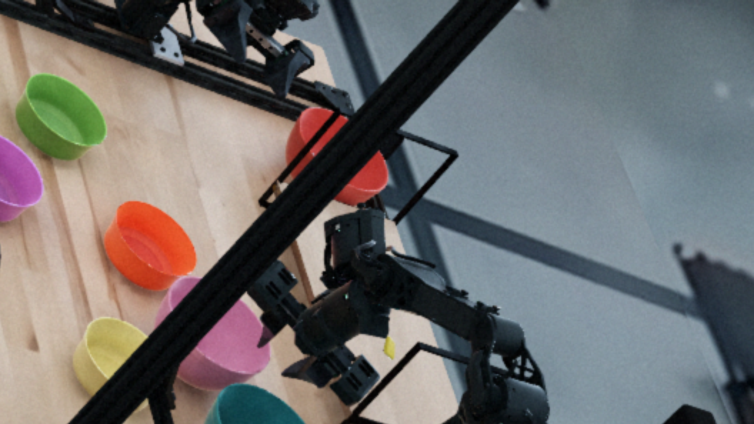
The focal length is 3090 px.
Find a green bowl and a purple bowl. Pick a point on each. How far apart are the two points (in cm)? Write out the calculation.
Green bowl: pixel (79, 124), depth ≈ 383.9 cm
Purple bowl: pixel (3, 172), depth ≈ 367.4 cm
Gap across the image ≈ 10.1 cm
Depth gap = 383.9 - 367.4 = 16.5 cm
Distance = √(gap across the image² + depth gap²) = √(10.1² + 16.5²) = 19.3 cm
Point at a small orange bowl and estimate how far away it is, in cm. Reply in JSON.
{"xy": [142, 244], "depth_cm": 376.9}
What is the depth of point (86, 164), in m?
3.815
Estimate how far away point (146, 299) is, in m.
3.704
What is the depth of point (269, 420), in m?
3.613
